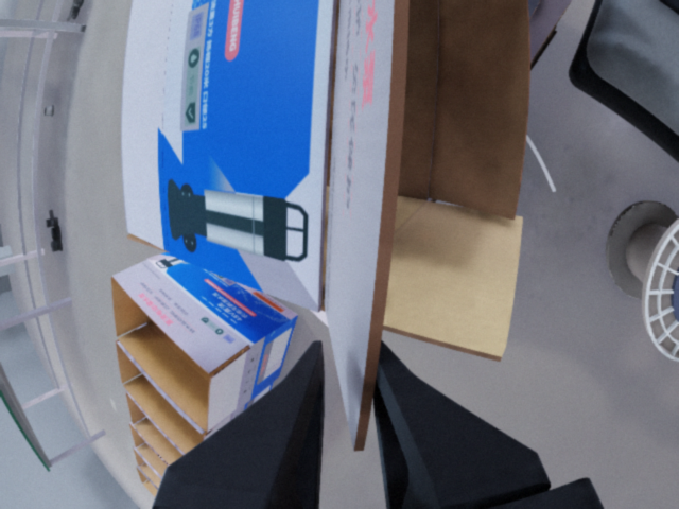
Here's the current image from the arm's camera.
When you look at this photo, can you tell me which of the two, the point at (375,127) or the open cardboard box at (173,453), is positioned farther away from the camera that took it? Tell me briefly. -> It would be the open cardboard box at (173,453).
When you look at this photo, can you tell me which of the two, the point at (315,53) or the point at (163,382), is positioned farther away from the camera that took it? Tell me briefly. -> It would be the point at (163,382).
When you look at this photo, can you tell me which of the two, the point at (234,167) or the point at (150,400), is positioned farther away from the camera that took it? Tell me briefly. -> It would be the point at (150,400).
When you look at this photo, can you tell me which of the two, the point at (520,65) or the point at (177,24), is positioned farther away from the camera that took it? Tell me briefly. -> It would be the point at (520,65).
